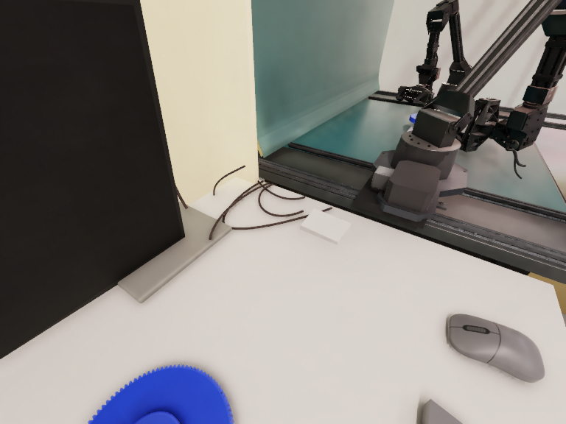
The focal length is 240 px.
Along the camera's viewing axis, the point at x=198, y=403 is 0.26 m out.
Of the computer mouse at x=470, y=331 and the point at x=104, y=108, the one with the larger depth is the computer mouse at x=470, y=331.
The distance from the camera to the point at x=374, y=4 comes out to 1.06 m.
